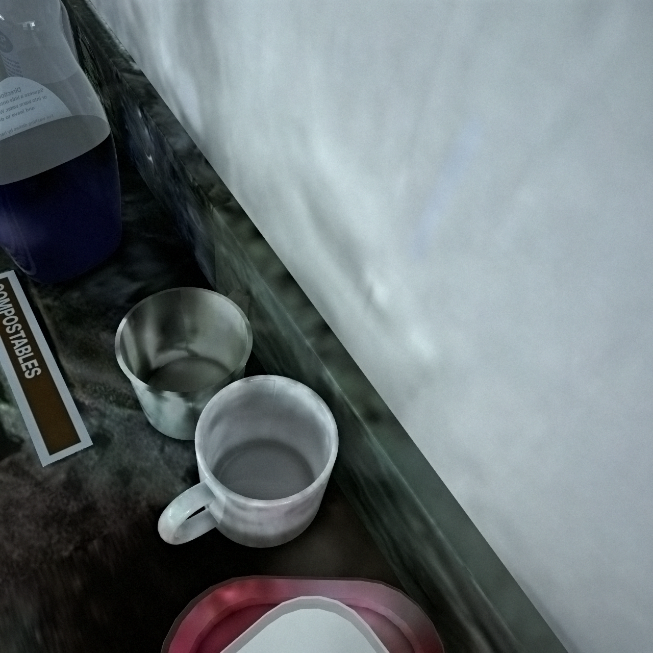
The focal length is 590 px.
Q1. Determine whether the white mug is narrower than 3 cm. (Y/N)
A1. N.

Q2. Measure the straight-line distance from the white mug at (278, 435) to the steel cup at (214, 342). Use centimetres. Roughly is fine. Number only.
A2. 9

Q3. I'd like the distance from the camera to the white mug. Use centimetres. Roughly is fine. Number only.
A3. 41

